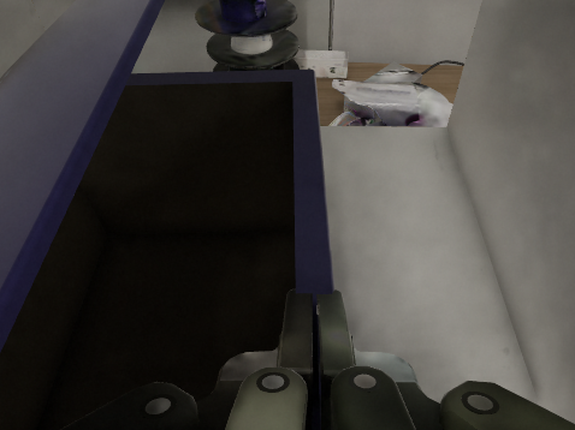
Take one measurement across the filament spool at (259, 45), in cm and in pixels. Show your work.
Physical size ~ 19.7 cm
Endpoints: (210, 55), (297, 38)
Size in the image = sqrt((297 - 210)**2 + (55 - 38)**2) = 89 px
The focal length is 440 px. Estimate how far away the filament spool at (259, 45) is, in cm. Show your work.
Depth = focal length * physical size / size in the image = 440 * 19.7 / 89 = 97.4 cm
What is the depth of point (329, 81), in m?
1.116
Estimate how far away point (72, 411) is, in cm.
19.0
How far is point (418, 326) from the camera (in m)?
0.225
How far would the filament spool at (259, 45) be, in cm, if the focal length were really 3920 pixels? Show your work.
Depth = focal length * physical size / size in the image = 3920 * 19.7 / 89 = 867.7 cm
